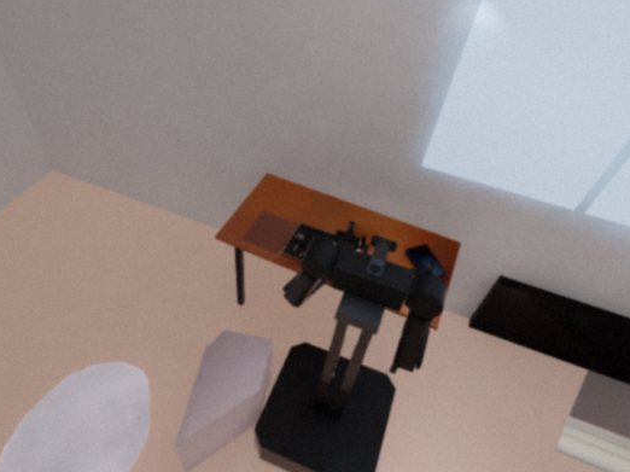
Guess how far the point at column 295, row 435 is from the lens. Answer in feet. around 6.9 feet
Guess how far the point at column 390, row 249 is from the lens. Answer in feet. around 5.1 feet
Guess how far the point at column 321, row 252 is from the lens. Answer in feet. around 5.1 feet
